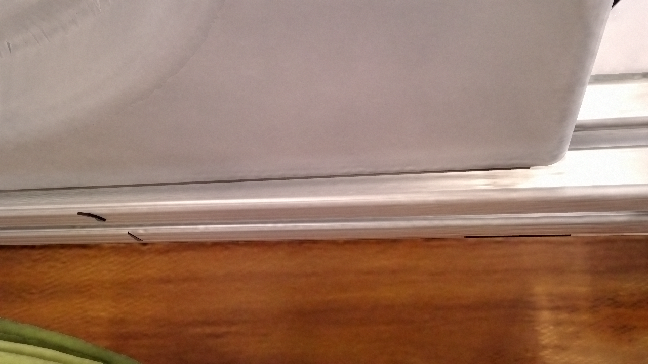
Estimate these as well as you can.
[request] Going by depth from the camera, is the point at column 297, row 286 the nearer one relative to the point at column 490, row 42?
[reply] no
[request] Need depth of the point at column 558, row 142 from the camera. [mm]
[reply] Roughly 177 millimeters.
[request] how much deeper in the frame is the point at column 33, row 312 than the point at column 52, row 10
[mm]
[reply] That's about 83 millimeters.
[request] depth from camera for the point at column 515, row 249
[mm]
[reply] Depth: 225 millimeters.
